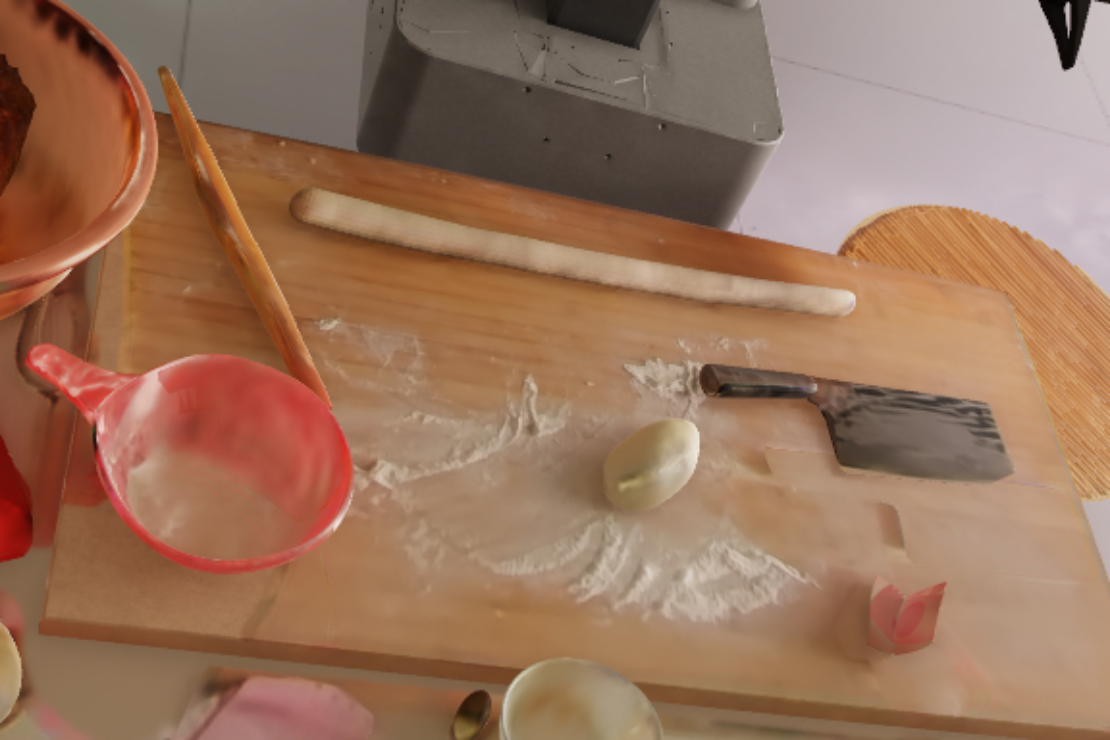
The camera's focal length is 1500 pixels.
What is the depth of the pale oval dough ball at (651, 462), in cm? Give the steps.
Actual size ≈ 5.6 cm
Edge pixels: (626, 437), (678, 489)
Apparent size = sqrt((678 - 626)^2 + (489 - 437)^2) = 74 px
Depth = focal length * actual size / apparent size = 1500 * 5.6 / 74 = 113.5 cm
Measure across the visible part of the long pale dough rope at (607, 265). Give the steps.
Actual size ≈ 50.8 cm
Edge pixels: (289, 204), (849, 312)
Apparent size = sqrt((849 - 289)^2 + (312 - 204)^2) = 570 px
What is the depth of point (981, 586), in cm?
122.8
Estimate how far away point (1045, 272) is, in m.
1.896
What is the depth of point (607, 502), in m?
1.143
